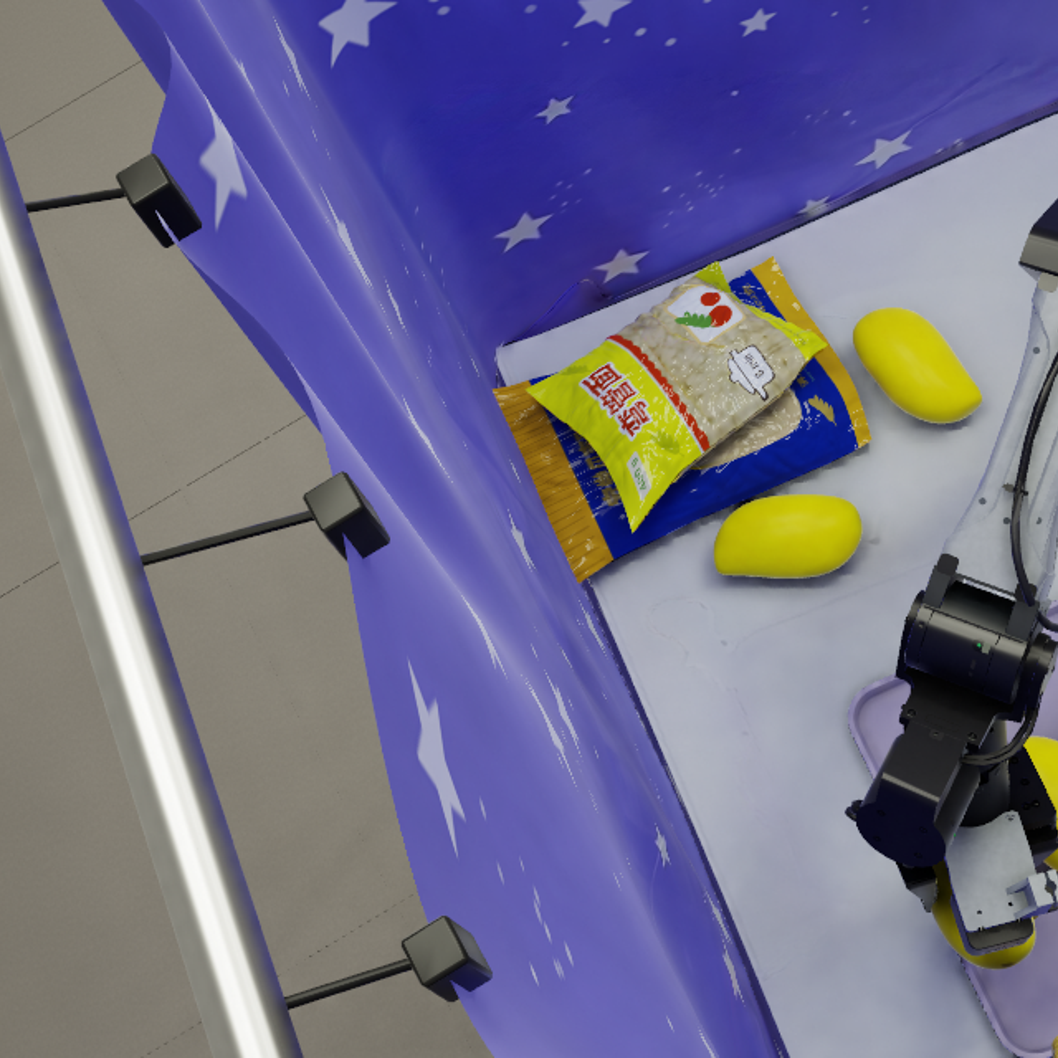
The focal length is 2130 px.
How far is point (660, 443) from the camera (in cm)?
160.5
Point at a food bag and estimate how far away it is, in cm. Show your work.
Location: (693, 362)
Opposite edges: (594, 449), (772, 315)
Span in the image = sqrt((772 - 594)**2 + (449 - 315)**2) = 223 px
Physical span ~ 17.6 cm
Distance from the camera = focal length * physical span / span in the image = 2130 * 17.6 / 223 = 168.1 cm
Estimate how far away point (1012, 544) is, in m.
1.206
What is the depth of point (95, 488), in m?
0.558
